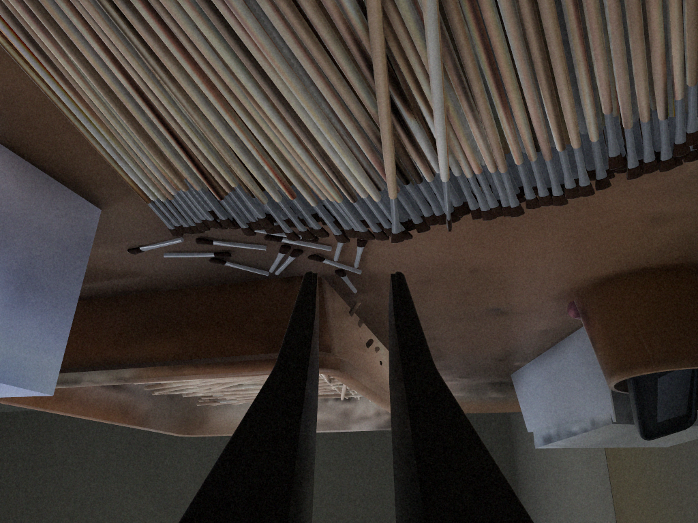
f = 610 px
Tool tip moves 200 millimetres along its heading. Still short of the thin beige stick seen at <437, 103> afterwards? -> no
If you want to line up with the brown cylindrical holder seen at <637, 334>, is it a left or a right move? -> right
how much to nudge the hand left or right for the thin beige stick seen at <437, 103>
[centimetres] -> 2.7 centimetres to the right
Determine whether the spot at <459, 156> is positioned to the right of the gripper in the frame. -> yes
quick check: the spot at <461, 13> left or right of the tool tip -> right
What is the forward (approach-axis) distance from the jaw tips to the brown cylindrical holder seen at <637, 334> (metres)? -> approximately 0.152 metres
